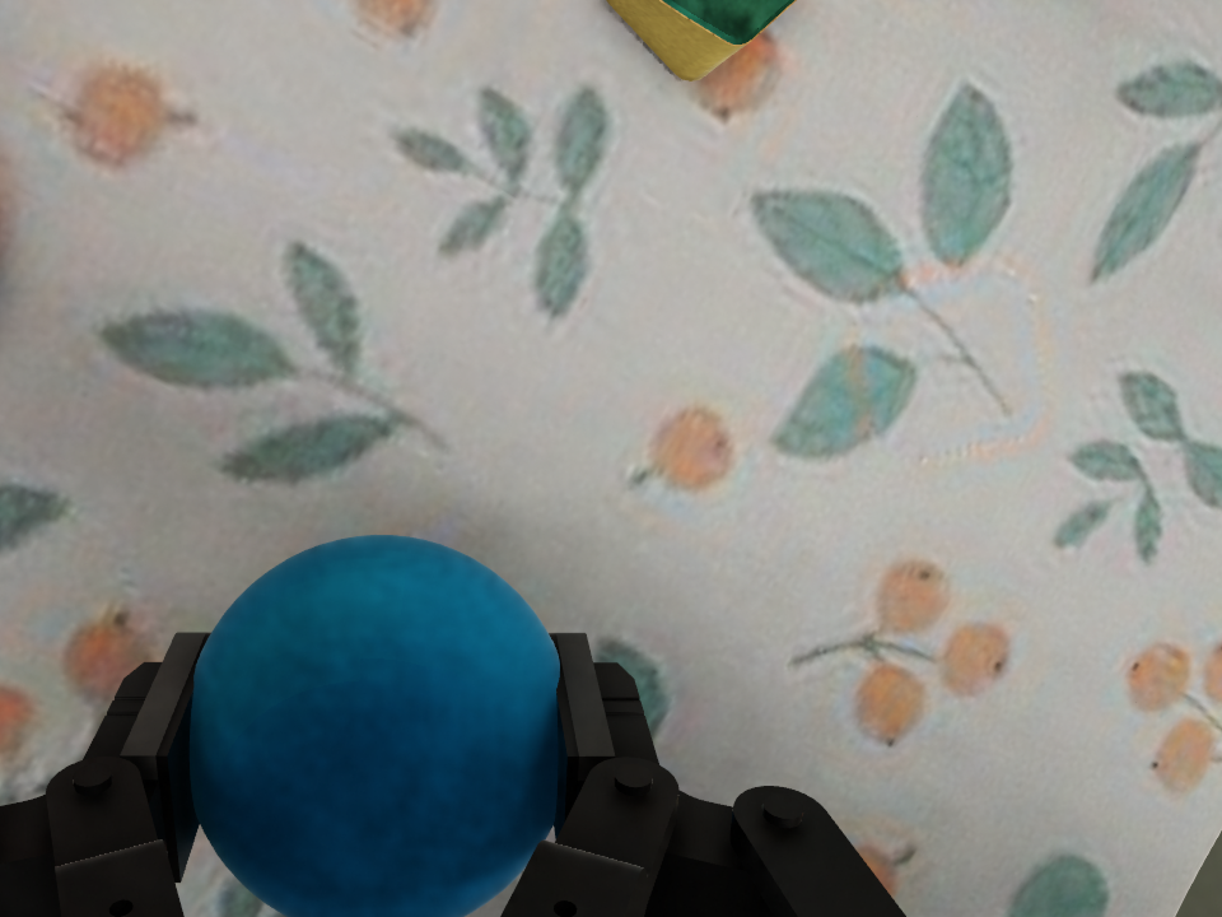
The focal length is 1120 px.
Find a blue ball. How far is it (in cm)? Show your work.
Position in the image: (428, 801)
Edges: (189, 725), (557, 725)
Apparent size = 557 - 189 = 368 px
Actual size ~ 5.4 cm
Distance = focal length * actual size / apparent size = 1120 * 5.4 / 368 = 16.4 cm
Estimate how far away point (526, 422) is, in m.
0.285
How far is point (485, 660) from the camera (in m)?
0.161
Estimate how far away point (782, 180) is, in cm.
28.9
